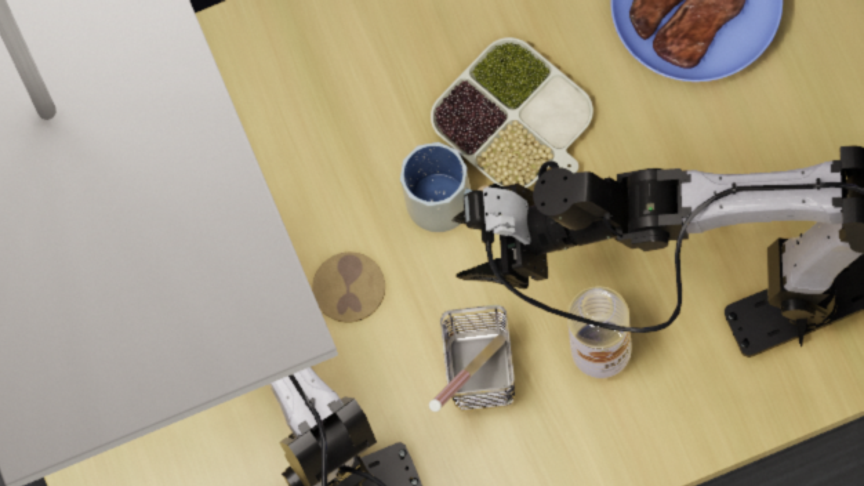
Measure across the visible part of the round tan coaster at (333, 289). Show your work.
Actual size ≈ 9.1 cm
Edge pixels: (333, 255), (365, 318)
Size in the image = √((365 − 333)² + (318 − 255)²) = 71 px
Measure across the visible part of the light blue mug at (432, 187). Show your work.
Actual size ≈ 8.1 cm
Edge pixels: (403, 194), (469, 180)
Size in the image = √((469 − 403)² + (194 − 180)²) = 67 px
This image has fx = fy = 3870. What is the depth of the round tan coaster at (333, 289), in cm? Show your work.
Depth = focal length × actual size / size in the image = 3870 × 9.1 / 71 = 496.0 cm
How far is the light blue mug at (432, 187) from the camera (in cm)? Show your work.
Depth = focal length × actual size / size in the image = 3870 × 8.1 / 67 = 467.9 cm
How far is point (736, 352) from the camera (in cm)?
472.2
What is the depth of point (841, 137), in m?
4.79
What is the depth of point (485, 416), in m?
4.73
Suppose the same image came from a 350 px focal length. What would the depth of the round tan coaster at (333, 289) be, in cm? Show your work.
Depth = focal length × actual size / size in the image = 350 × 9.1 / 71 = 44.9 cm
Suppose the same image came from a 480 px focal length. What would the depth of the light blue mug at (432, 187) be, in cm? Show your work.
Depth = focal length × actual size / size in the image = 480 × 8.1 / 67 = 58.0 cm
